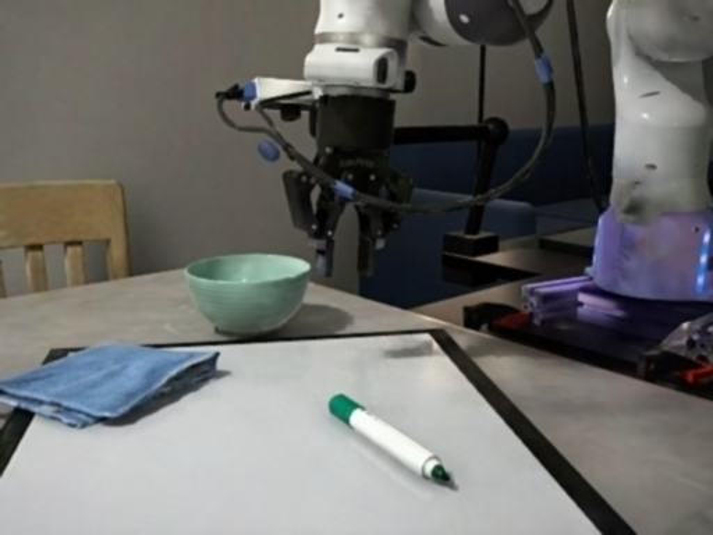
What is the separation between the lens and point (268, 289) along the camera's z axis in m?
0.893

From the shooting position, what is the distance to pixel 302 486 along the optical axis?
1.832ft

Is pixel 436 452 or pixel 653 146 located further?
pixel 653 146

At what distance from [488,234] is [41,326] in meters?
0.852

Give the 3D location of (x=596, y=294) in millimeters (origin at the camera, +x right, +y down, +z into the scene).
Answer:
(304, 34, 1010)

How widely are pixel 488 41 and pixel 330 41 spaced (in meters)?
0.140

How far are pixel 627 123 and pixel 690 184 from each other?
0.103 meters

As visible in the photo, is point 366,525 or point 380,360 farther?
point 380,360

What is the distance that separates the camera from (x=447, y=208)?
0.629 metres

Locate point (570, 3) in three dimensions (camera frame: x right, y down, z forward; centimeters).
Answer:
(25.1, -31.0, 93.6)

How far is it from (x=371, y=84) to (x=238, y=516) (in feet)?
1.199

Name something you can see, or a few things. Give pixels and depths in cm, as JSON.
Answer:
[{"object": "chair", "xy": [61, 219], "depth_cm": 127.8}, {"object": "dark slab", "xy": [580, 238], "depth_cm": 155.2}, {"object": "blue cloth", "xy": [98, 394], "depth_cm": 68.4}, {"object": "white marker", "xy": [425, 459], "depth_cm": 56.4}, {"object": "green bowl", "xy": [261, 303], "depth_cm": 89.7}]

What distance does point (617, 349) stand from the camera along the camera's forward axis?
0.935 meters

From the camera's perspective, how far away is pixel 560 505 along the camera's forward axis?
0.534m

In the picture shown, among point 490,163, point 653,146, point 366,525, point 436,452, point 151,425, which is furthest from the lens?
point 490,163

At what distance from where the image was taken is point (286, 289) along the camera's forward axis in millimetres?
907

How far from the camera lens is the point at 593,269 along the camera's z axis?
105.4cm

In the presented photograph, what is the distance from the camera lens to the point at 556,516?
0.521 meters
